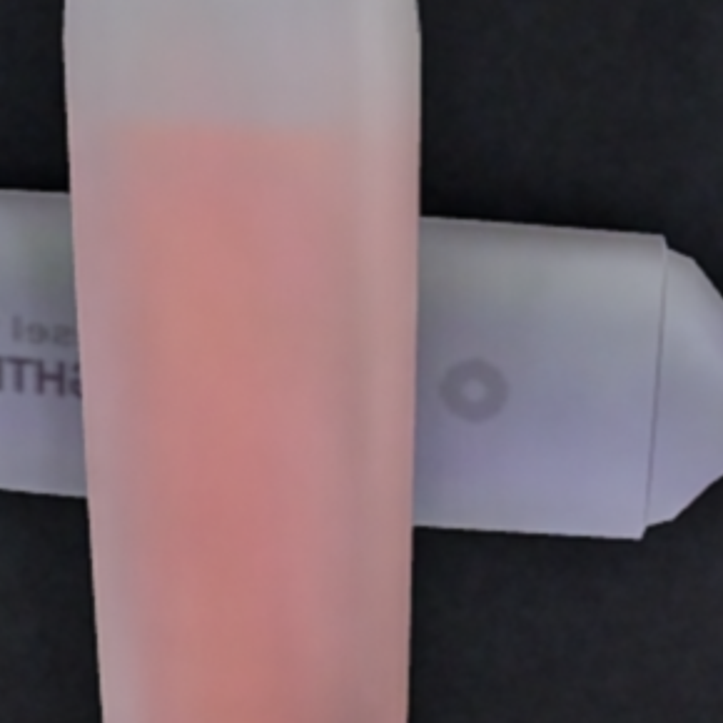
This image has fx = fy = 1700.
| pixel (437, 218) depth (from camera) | 13.7 centimeters. |
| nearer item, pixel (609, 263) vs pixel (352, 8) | Pixel (352, 8). |
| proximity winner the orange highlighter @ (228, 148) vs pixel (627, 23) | The orange highlighter @ (228, 148). |
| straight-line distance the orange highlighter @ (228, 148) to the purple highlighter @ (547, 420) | 3.5 centimeters. |
